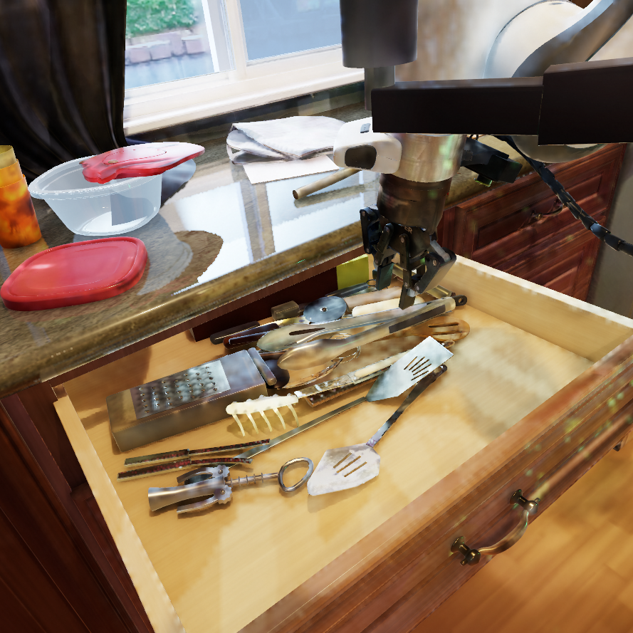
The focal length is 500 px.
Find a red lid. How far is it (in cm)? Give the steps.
Pixel: (77, 282)
Opposite edges: (2, 286), (146, 262)
Span in pixels = sqrt((146 - 2)**2 + (286 - 262)**2) = 146 px
True span ~ 16.7 cm
Depth = focal length * true span / span in pixels = 500 * 16.7 / 146 = 57.2 cm
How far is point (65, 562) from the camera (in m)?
0.659
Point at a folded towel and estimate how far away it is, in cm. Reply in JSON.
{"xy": [297, 145], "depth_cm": 95.3}
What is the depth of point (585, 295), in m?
1.246
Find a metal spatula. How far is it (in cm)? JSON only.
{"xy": [390, 387], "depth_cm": 61.7}
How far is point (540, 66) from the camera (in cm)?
36.3
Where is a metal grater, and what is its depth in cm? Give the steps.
Pixel: (134, 423)
Opposite edges: (110, 426), (271, 371)
Span in pixels = sqrt((271 - 110)**2 + (426 - 371)**2) = 170 px
True span ~ 19.7 cm
Depth = focal length * true span / span in pixels = 500 * 19.7 / 170 = 57.9 cm
